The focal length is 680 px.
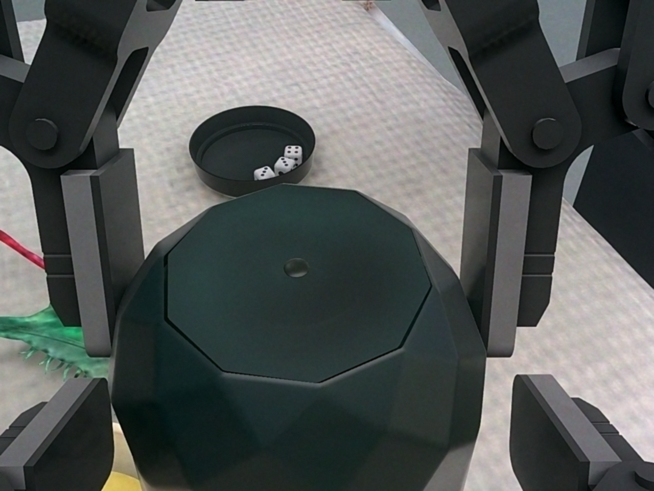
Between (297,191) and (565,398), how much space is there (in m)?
0.064

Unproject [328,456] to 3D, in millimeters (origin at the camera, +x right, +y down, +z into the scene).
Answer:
(0, 32, 102)

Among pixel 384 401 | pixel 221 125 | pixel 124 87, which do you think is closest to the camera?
pixel 384 401

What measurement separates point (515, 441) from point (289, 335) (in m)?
0.063

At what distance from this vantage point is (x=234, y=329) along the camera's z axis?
0.107 meters

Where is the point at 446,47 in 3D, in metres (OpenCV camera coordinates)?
(0.022, -0.037, 0.127)

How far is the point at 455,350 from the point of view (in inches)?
4.41

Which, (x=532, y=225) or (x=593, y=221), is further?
(x=593, y=221)

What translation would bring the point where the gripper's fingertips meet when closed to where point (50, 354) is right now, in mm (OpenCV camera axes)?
(-124, 15, 161)

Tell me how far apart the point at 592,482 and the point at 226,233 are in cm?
7.4

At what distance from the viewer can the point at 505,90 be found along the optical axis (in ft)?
0.359

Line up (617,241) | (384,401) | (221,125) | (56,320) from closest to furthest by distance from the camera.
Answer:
(384,401), (56,320), (221,125), (617,241)

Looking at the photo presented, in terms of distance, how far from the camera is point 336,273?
4.53 inches

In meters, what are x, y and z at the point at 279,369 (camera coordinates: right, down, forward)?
(-0.007, 0.019, 0.102)

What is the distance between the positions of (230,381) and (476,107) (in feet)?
0.229

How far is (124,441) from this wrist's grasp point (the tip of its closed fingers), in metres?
0.113

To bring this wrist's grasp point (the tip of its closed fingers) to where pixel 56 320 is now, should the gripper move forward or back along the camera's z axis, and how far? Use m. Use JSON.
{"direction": "forward", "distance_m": 0.180}

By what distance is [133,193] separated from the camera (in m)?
0.136

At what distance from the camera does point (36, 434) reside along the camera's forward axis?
0.115 m

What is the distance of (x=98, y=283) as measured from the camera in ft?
0.402

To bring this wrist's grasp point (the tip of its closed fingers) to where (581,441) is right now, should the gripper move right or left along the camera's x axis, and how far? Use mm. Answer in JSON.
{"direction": "right", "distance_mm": 45}

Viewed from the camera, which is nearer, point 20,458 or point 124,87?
point 20,458

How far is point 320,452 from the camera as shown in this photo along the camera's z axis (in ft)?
0.334

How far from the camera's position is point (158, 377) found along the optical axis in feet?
0.352

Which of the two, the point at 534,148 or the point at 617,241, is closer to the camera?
the point at 534,148

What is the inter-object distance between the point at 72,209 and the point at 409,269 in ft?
0.195

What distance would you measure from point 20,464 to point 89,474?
26 millimetres
